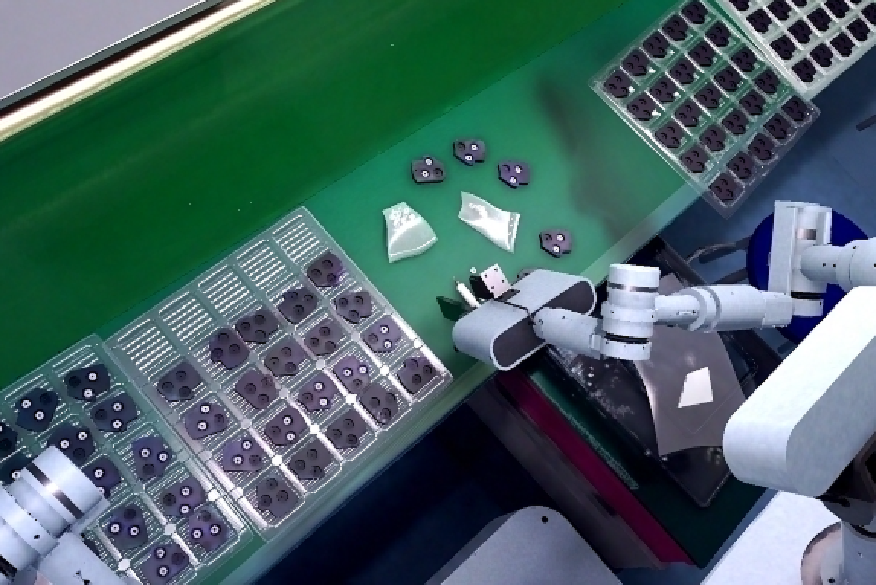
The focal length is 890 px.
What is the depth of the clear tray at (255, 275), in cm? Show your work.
Actual size ≈ 30.4 cm
Edges: (184, 444), (373, 284)
Size in pixels = √((373 − 184)² + (444 − 284)²) = 248 px
Distance = focal length × actual size / size in pixels = 890 × 30.4 / 248 = 109.1 cm
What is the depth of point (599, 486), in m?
1.48
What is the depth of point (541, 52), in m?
1.40
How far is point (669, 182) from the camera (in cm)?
138.1
